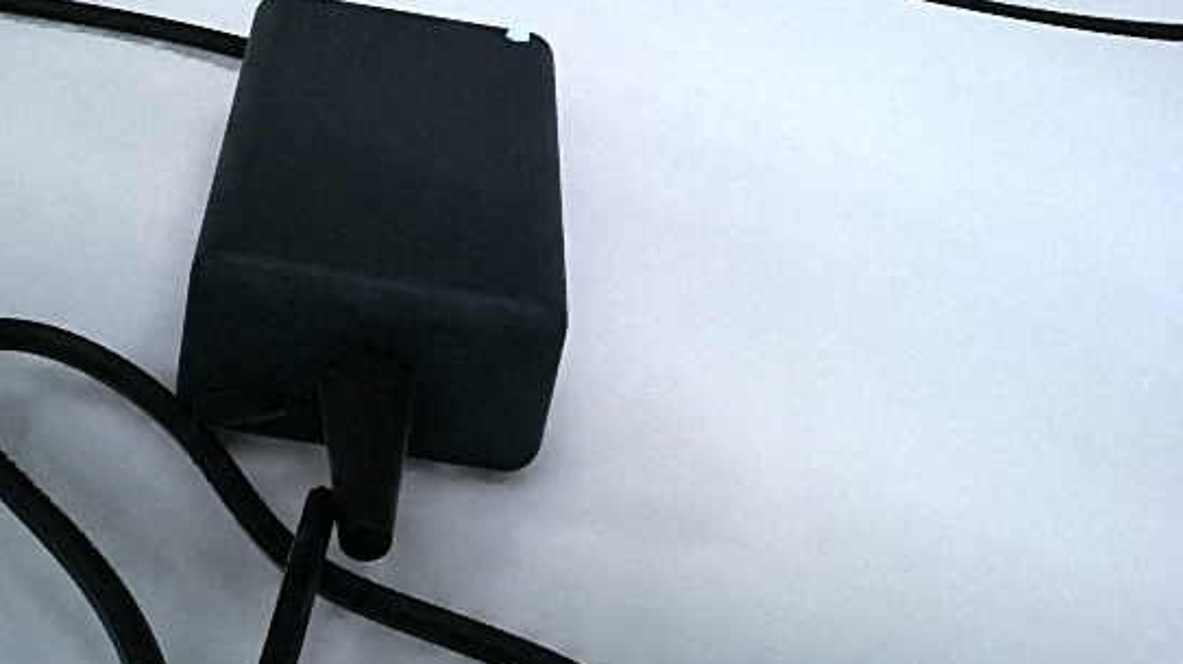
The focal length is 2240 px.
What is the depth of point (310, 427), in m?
0.30
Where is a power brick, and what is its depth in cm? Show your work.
Pixel: (349, 149)
Opposite edges: (194, 257), (568, 312)
Size in pixels = √((568 - 194)² + (312 - 257)²) = 378 px
Actual size ≈ 4.9 cm
Distance = focal length × actual size / size in pixels = 2240 × 4.9 / 378 = 29.0 cm
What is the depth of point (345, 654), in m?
0.27
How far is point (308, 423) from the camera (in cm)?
29.7
